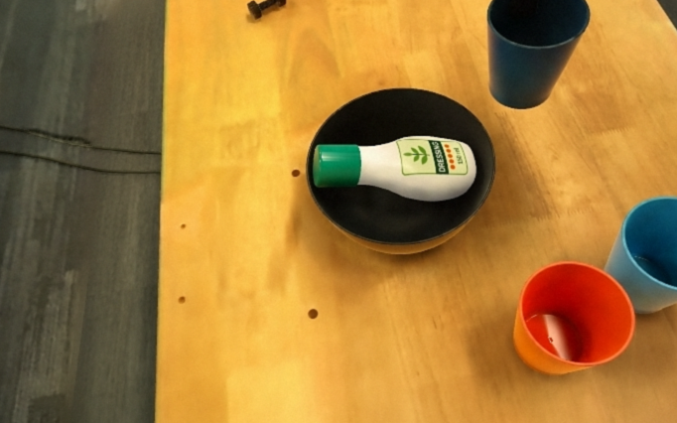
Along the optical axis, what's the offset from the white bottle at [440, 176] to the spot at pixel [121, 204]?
Around 102.7 centimeters, I think.
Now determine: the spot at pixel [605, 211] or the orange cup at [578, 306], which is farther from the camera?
The spot at pixel [605, 211] is further away.
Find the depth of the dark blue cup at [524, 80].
I'd estimate 43.4 centimeters.
